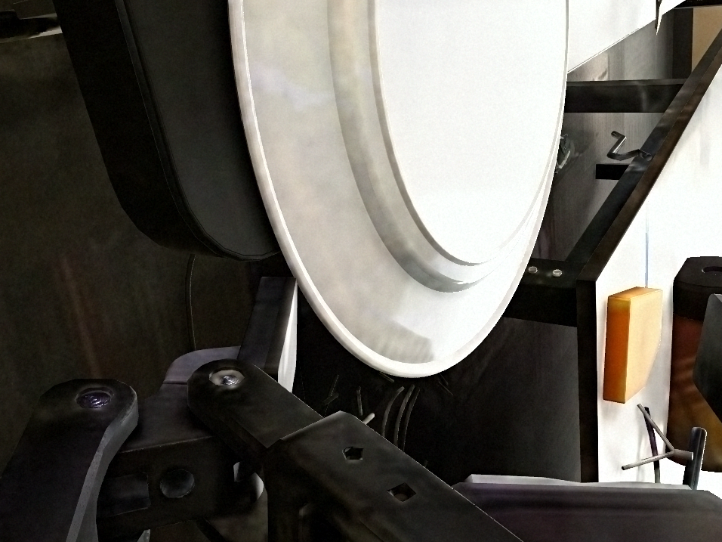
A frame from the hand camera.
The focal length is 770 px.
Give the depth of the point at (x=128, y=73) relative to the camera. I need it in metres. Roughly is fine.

0.12 metres

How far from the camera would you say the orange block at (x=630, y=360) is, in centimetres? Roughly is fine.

100 centimetres

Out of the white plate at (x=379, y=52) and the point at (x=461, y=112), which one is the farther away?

the point at (x=461, y=112)

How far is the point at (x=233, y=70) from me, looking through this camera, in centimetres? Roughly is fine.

14 centimetres

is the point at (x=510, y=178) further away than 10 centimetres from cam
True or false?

true

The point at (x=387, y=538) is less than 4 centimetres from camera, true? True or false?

false

